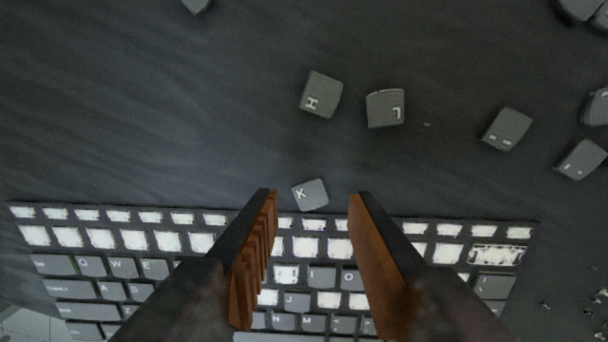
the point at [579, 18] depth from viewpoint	7.0 centimetres
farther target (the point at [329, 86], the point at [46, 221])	the point at [46, 221]
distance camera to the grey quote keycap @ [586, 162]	8.7 centimetres
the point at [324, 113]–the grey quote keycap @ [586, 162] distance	11.8 centimetres
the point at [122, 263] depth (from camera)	11.2 centimetres
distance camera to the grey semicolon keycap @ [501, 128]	8.3 centimetres
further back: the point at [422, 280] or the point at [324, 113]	the point at [324, 113]
